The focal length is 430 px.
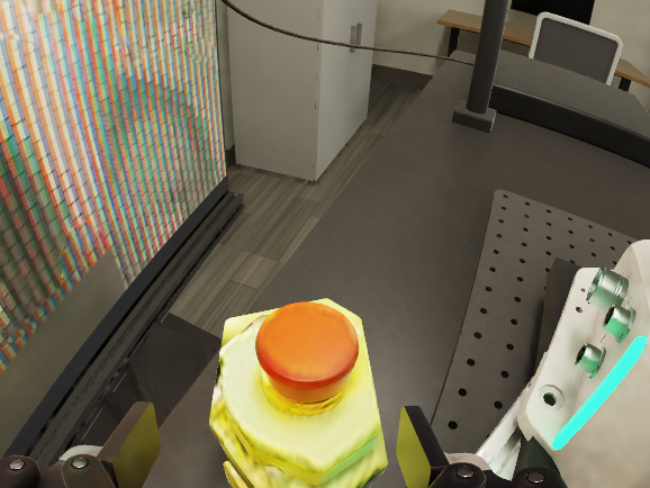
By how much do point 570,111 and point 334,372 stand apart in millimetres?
645

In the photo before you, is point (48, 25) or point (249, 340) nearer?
point (249, 340)

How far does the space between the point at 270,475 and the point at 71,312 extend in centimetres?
112.3

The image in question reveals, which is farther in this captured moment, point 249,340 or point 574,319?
point 574,319

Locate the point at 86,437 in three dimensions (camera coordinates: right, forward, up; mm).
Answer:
(-699, 1034, -565)

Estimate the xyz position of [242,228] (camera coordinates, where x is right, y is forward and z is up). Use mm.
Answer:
(-356, 1832, 67)

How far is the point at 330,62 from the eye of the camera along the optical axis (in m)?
1.795

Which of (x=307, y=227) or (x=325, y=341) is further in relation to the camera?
(x=307, y=227)

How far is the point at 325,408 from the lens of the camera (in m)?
0.166

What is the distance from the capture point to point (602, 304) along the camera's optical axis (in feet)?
0.659

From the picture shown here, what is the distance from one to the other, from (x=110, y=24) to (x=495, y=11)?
93.9cm

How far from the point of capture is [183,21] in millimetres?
1243

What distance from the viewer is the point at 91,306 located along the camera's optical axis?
113.3cm

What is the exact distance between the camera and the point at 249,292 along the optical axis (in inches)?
60.78

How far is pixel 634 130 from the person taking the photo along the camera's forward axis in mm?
562

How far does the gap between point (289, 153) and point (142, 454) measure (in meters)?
1.982

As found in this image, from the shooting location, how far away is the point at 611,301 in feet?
0.645
